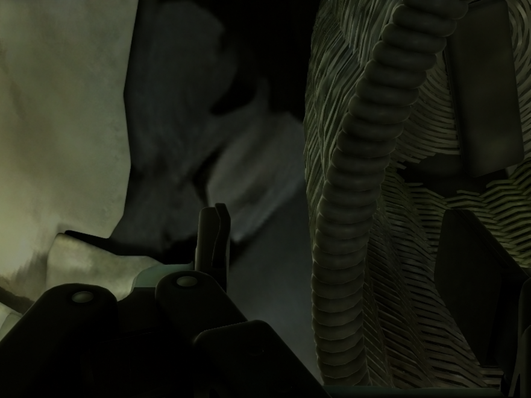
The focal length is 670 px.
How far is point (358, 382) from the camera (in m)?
0.169
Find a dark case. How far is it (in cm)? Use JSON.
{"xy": [490, 72], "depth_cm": 38.5}
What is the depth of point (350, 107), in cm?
14.0
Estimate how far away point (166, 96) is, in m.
0.366
